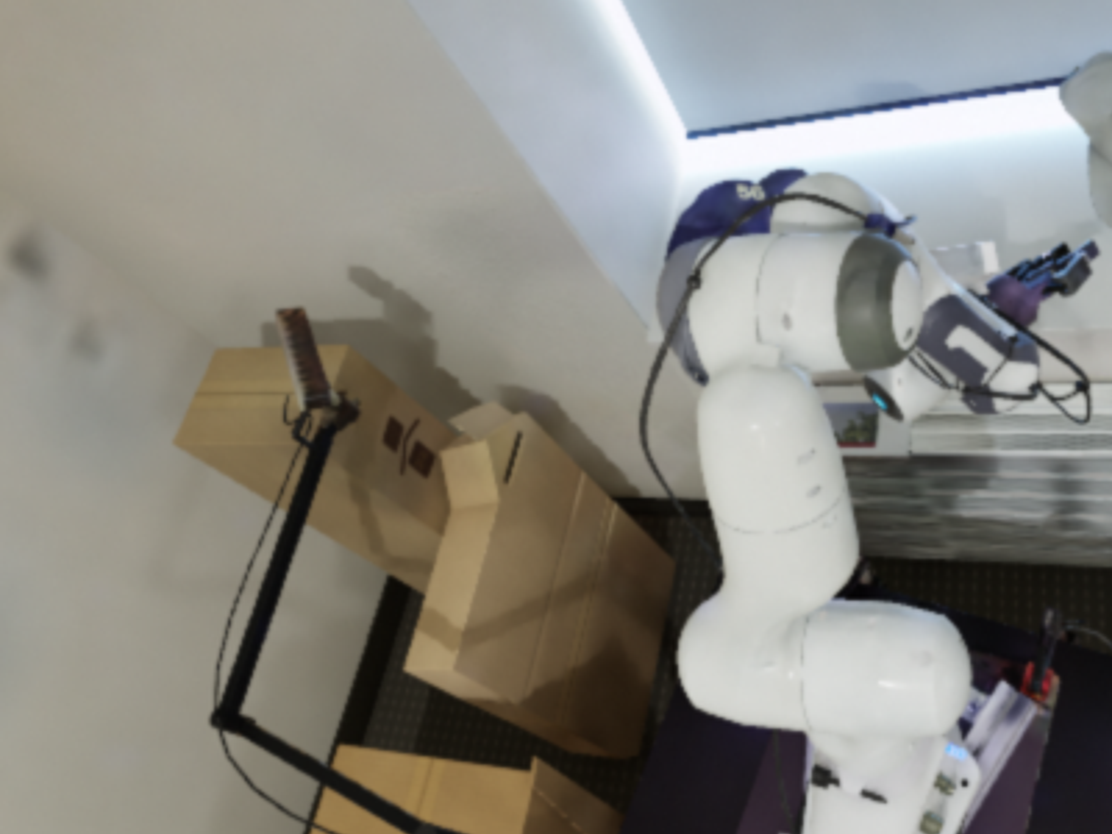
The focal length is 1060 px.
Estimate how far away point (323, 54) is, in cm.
123.6
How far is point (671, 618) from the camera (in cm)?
222.9
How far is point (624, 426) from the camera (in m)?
2.003
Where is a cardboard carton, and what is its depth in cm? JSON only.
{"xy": [537, 565], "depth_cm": 177.3}
